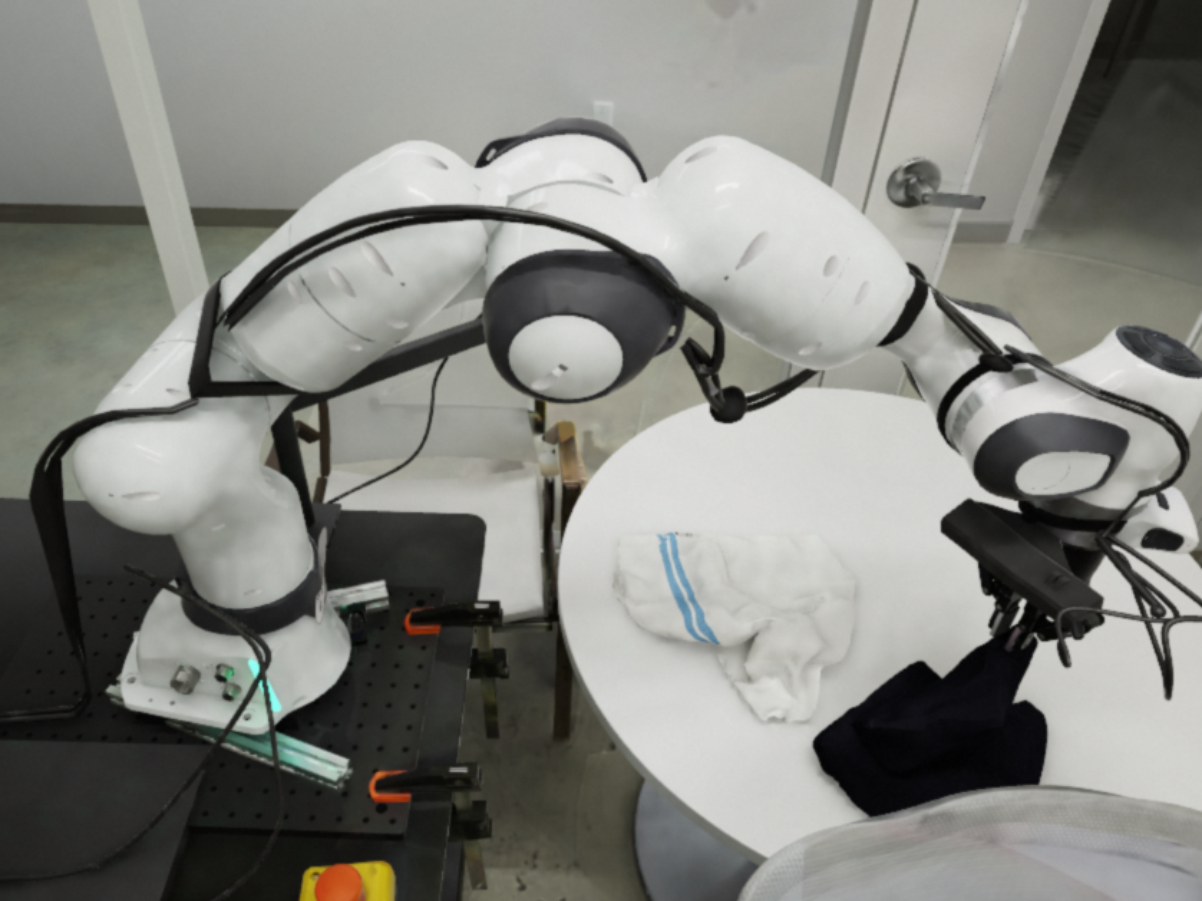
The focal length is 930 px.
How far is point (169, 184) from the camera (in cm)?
164.4
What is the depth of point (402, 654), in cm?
101.9
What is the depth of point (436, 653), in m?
1.035
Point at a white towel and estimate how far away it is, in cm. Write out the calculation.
Position in the image: (779, 606)
Endpoints: (638, 626), (853, 628)
Size in pixels = √((853 − 638)² + (628 − 626)²) = 215 px
True size ≈ 27.5 cm
Depth = focal length × true size / size in pixels = 930 × 27.5 / 215 = 119.0 cm
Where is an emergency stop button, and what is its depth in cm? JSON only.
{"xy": [339, 885], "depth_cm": 73.5}
